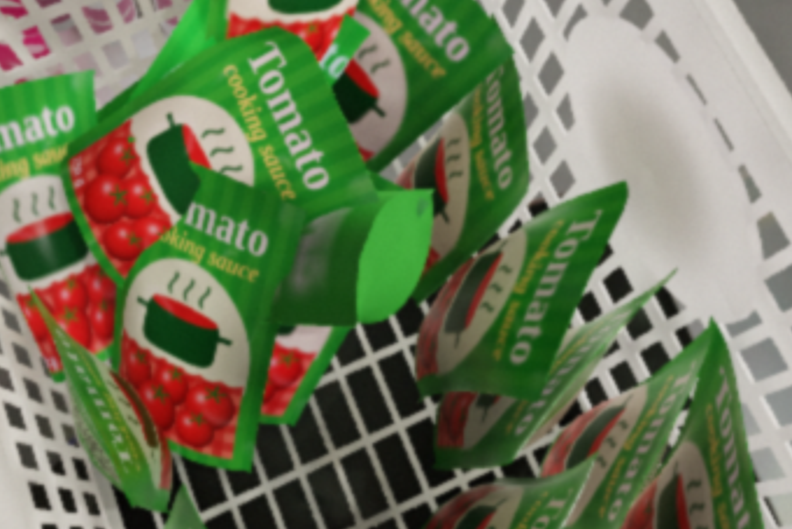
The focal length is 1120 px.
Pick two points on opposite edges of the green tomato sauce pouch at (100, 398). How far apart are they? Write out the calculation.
True span ≈ 3.3 cm
Endpoints: (72, 415), (127, 382)
Apparent span = sqrt((127 - 72)^2 + (415 - 382)^2) = 64 px
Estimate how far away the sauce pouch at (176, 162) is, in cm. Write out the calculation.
True span ≈ 16.1 cm
Endpoints: (67, 199), (340, 108)
Apparent span = sqrt((340 - 67)^2 + (199 - 108)^2) = 288 px
Distance = focal length * true span / apparent span = 1120 * 16.1 / 288 = 62.6 cm
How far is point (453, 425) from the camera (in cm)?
58.7
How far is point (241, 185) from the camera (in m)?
0.583
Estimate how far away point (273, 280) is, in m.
0.580
